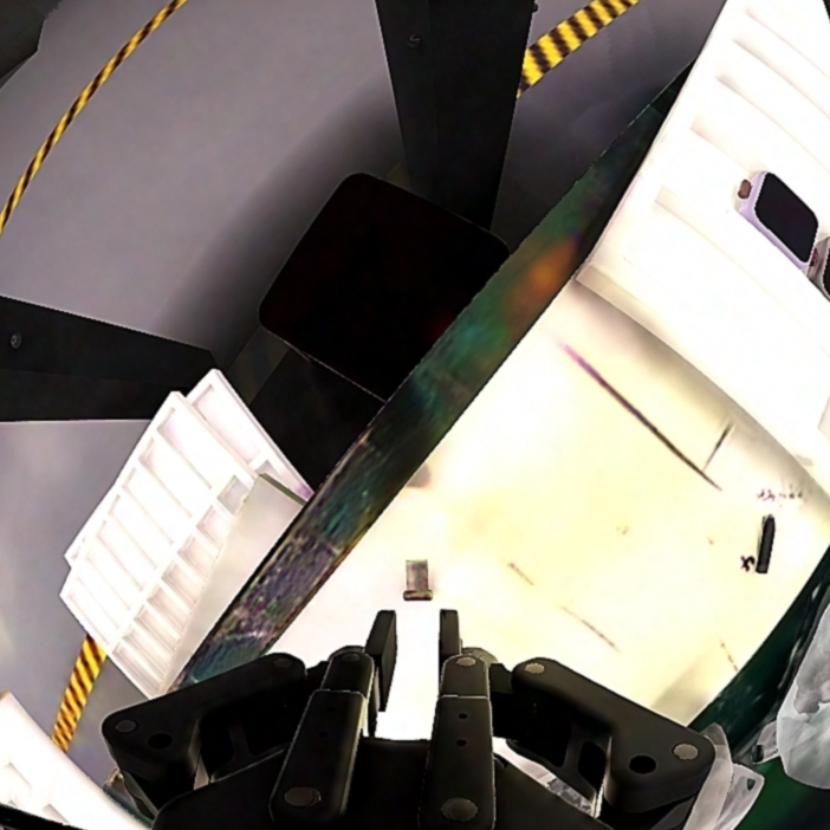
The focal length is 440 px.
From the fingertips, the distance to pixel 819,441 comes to 217 millimeters.
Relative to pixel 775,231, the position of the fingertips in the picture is lower.
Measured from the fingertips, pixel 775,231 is 259 millimeters away.
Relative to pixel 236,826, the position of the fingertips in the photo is higher.
